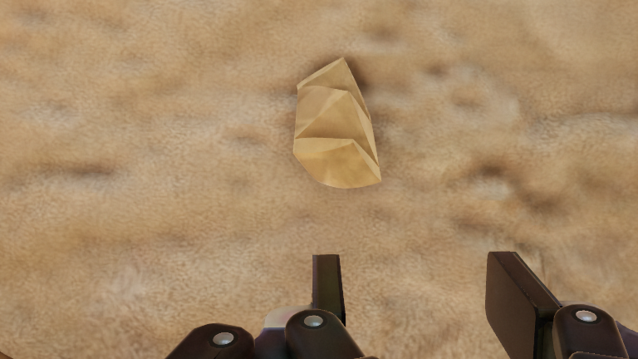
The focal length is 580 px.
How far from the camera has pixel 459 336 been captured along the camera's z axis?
0.255 meters

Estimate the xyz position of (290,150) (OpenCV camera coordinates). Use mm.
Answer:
(-12, -12, 248)

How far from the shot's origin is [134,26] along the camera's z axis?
25.2 centimetres

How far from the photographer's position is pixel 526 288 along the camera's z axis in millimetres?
141

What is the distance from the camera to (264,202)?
252mm

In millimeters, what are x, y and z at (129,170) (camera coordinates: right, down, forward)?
(-82, -4, 250)

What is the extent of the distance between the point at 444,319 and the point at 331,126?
107 mm

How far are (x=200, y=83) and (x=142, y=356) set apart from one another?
0.121 metres

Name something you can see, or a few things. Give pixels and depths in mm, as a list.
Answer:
- tan faceted block [350,149]: 193 mm

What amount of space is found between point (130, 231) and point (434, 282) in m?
0.134

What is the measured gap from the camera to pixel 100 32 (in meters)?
0.252

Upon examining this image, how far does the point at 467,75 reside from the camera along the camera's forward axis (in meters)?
0.253

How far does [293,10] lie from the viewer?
0.833 feet

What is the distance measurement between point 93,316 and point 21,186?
0.211ft

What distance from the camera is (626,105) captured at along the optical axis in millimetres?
262
